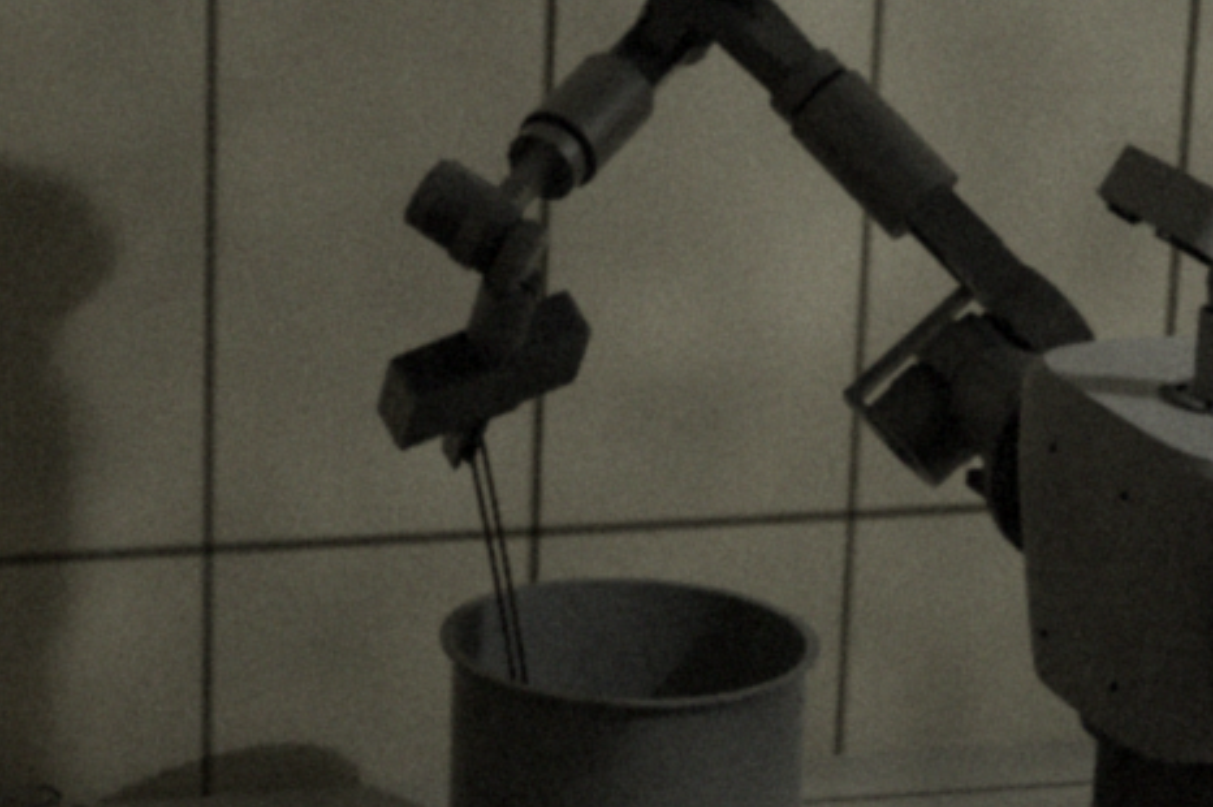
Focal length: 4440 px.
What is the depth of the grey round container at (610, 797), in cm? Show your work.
Physical size ≈ 30.4 cm
Edge pixels: (448, 797), (801, 797)
Size in pixels = 801 − 448 = 353 px
Depth = focal length × physical size / size in pixels = 4440 × 30.4 / 353 = 382.4 cm
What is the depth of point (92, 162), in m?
4.028
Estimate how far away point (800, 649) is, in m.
3.871
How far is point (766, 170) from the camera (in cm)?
418.1
